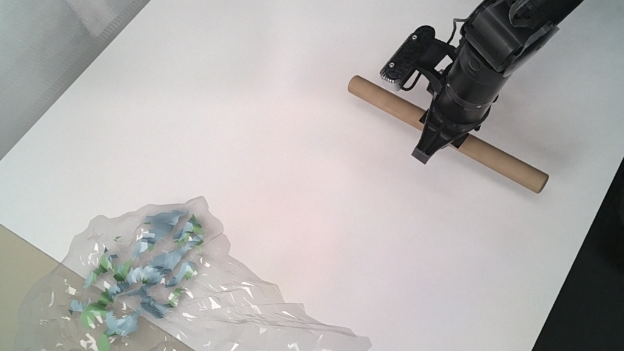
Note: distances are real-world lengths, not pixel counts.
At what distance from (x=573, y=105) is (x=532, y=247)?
0.725 feet

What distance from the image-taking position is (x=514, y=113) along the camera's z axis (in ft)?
2.945

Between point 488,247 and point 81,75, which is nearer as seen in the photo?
point 488,247

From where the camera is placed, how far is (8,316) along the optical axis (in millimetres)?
839

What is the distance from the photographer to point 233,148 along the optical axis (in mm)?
924

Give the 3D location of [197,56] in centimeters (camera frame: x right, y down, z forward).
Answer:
(-17.5, -18.2, 101.7)

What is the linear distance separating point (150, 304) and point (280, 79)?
375 mm

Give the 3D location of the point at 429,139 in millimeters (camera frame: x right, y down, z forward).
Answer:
(131, -40, 745)

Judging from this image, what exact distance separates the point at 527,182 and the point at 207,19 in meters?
0.561

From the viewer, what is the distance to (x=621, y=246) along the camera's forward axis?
1.428 meters

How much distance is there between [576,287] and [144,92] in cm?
107.8

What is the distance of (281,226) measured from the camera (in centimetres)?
85.3

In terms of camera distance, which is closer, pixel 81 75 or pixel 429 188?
pixel 429 188

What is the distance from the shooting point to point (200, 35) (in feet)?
3.408

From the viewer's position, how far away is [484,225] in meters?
0.821

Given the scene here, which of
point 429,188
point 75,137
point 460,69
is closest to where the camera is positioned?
point 460,69

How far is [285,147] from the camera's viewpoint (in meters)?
0.914
